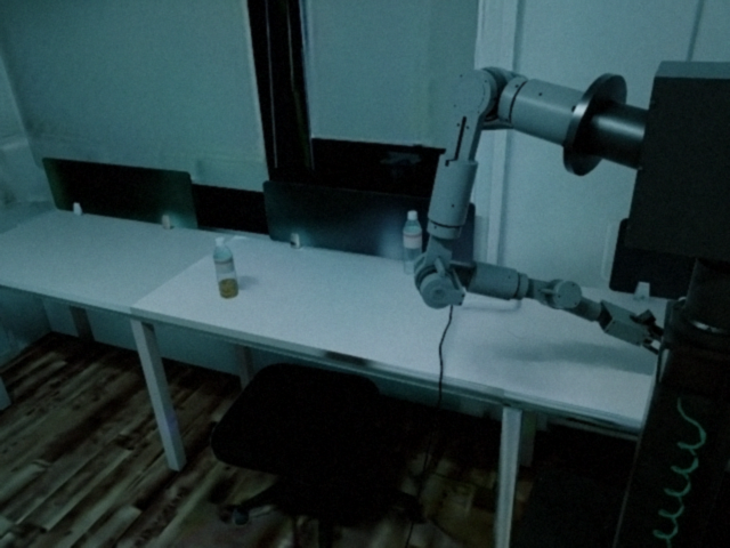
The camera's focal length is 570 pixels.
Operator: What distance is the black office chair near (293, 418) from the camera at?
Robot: 6.0 feet
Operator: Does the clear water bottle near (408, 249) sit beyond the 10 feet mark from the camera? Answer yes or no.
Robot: no
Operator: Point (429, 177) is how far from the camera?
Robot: 7.2 feet
